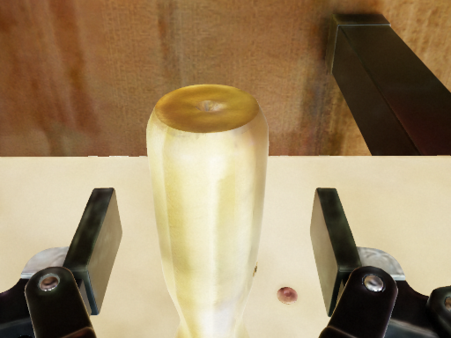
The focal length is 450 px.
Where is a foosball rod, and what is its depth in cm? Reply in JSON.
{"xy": [228, 146], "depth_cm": 11.4}
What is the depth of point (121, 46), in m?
0.951
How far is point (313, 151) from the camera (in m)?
1.113
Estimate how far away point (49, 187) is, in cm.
40.4
